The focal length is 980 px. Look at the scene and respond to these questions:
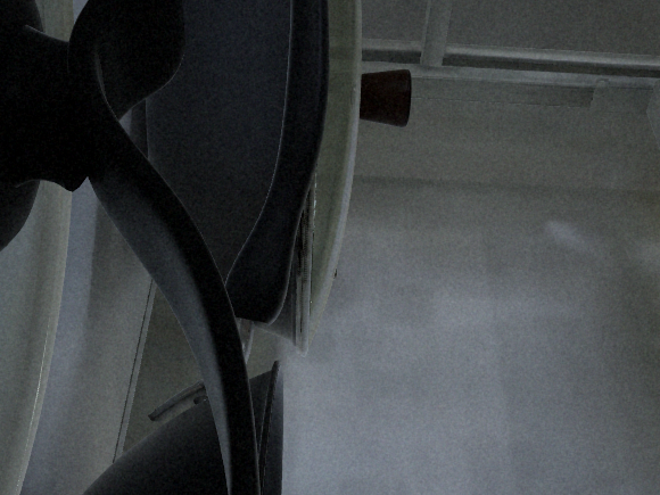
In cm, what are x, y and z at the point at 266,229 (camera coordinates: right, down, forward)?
(-2.4, -0.7, 37.3)

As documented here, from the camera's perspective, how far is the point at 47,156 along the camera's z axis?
0.601ft

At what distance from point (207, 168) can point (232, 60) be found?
5.7 centimetres

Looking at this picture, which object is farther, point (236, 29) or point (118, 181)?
point (236, 29)

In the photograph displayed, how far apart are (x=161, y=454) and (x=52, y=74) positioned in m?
0.157

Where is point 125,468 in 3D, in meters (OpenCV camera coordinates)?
(-0.066, 0.071, 0.315)

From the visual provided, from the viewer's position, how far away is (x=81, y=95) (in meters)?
0.178

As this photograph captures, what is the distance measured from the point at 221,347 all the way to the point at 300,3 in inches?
10.85

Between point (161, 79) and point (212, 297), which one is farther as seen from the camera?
point (161, 79)

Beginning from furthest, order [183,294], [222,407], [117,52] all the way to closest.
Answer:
[117,52]
[183,294]
[222,407]

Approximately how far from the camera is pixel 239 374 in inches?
5.24

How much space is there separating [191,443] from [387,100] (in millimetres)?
347

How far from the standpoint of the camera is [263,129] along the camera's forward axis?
47.3 centimetres

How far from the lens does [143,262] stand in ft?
0.583

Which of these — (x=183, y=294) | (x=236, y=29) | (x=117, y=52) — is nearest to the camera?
(x=183, y=294)

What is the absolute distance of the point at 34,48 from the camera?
18.7 cm

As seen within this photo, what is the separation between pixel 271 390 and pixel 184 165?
0.224 m

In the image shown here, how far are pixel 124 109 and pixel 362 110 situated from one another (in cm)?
40.7

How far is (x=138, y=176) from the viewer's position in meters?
0.163

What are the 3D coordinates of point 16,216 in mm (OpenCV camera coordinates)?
(-63, -6, 196)

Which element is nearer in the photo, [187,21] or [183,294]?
[183,294]

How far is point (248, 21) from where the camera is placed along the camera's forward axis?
47.1 cm

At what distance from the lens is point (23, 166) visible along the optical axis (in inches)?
7.36
